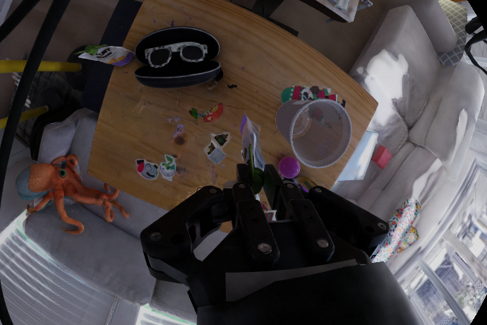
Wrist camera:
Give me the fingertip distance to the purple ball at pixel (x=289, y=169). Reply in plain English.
0.275 meters, roughly.
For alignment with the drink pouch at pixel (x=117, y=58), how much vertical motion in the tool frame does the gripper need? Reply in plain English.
The drink pouch at pixel (x=117, y=58) is 0.135 meters up.
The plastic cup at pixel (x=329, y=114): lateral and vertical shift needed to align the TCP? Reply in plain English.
0.179 meters right and 0.029 meters up, roughly.
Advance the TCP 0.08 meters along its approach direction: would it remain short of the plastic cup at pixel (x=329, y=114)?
Yes
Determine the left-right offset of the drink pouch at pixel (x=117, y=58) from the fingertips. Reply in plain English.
Probably 0.224 meters left.
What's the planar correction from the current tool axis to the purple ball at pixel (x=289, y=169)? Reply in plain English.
To line the gripper up with the purple ball at pixel (x=289, y=169) in its own frame, it should move 0.122 meters right and 0.097 meters down.
